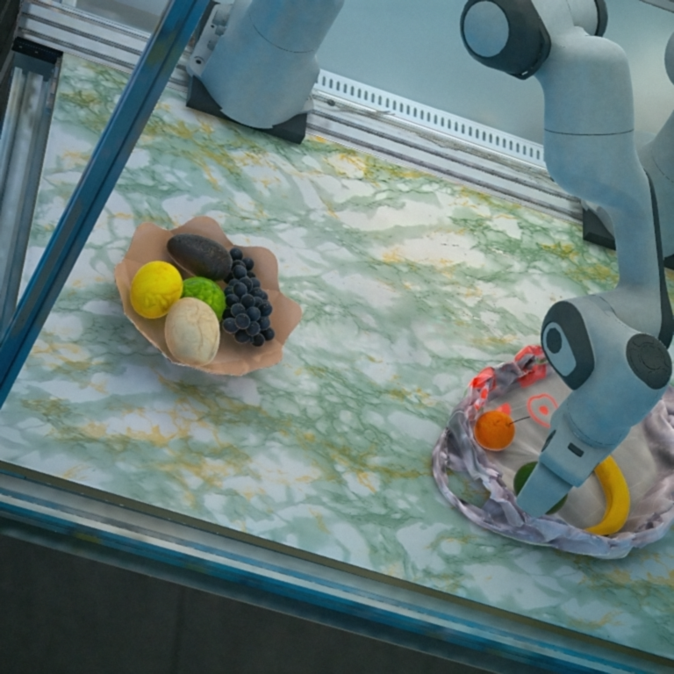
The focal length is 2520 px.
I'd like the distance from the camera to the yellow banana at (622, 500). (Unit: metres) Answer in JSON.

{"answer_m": 3.31}

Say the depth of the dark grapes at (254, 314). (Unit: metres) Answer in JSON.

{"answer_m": 3.18}

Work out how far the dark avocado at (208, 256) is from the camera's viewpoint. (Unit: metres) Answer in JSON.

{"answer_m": 3.20}

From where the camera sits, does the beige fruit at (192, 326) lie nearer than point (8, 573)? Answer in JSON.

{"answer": true}

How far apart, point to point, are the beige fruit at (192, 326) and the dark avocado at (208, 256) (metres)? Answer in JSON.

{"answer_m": 0.12}

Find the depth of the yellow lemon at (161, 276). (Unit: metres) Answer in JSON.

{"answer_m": 3.14}

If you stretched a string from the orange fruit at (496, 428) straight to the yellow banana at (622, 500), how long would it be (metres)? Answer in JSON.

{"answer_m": 0.20}

